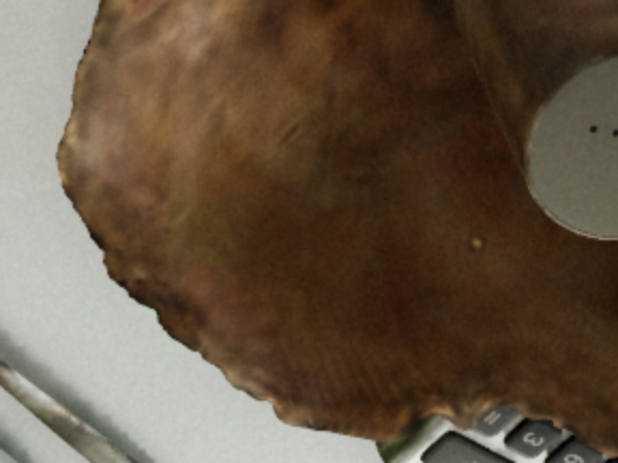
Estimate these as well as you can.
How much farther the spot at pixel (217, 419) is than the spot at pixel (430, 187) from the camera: 0.074 meters.
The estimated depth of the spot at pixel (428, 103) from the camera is 0.271 meters.
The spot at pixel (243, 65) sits 0.249 meters from the camera.
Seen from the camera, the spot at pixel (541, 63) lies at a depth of 0.191 meters.
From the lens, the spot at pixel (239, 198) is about 0.262 meters away.
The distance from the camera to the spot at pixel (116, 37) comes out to 0.225 meters.
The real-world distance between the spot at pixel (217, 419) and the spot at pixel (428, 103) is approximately 0.124 meters.
